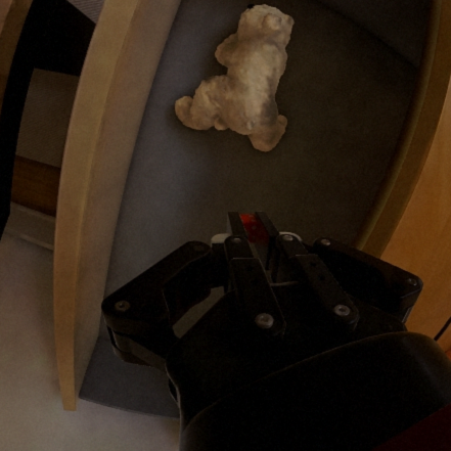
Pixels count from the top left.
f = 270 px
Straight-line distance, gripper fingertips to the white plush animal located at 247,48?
20.6 centimeters.
